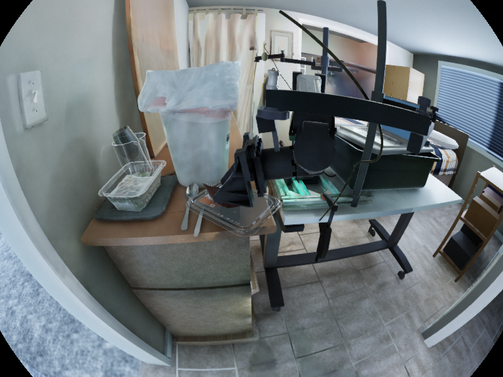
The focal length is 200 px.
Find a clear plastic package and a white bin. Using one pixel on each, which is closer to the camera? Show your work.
Clear plastic package: pixel (135, 200), depth ≈ 41.1 cm
White bin: pixel (207, 142), depth ≈ 47.5 cm
Comparison: 41.1 < 47.5
Answer: clear plastic package
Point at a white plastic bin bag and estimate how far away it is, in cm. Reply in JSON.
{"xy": [214, 99], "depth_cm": 41.7}
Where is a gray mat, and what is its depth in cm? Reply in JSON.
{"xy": [161, 201], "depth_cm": 47.2}
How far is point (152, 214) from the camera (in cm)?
42.7
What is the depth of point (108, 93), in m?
0.520
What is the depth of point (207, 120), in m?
0.442
